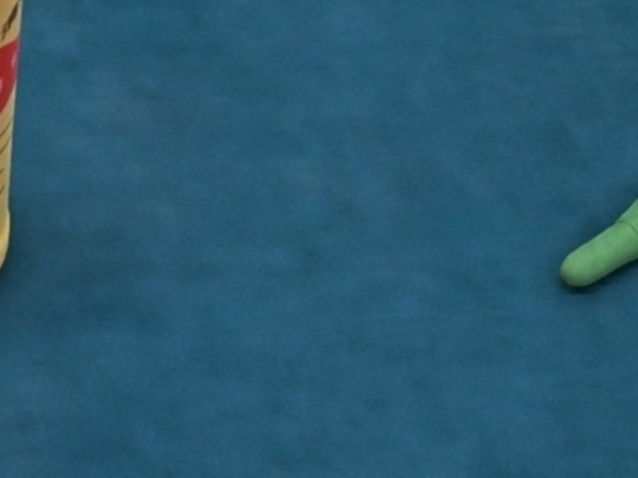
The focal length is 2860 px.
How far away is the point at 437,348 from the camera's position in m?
1.102

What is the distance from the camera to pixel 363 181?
45.52 inches

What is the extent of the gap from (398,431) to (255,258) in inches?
3.84

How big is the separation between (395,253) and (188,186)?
0.087 m

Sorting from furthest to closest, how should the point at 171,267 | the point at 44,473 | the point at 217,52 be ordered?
the point at 217,52 → the point at 171,267 → the point at 44,473

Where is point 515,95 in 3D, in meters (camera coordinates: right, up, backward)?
(0.083, 0.060, -1.201)

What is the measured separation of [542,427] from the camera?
1083mm

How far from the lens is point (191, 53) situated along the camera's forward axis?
3.912 ft

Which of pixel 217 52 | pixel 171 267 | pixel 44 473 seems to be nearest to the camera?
pixel 44 473

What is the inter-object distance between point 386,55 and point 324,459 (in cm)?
21.9

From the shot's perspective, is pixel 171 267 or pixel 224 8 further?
pixel 224 8

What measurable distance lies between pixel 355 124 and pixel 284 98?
0.104 ft

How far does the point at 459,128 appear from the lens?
1.184m

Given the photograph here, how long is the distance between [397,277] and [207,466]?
0.124m

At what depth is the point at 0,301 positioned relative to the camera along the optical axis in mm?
1089

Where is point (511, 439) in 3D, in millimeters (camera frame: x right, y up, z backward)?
(73, -76, -1077)

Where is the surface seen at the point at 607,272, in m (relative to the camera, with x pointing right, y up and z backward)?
(0.114, -0.013, -1.132)

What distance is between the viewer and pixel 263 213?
1137 millimetres

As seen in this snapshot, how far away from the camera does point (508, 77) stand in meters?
1.208

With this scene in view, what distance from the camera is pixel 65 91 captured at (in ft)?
3.832

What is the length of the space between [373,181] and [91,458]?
185 mm

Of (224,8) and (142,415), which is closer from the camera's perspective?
(142,415)
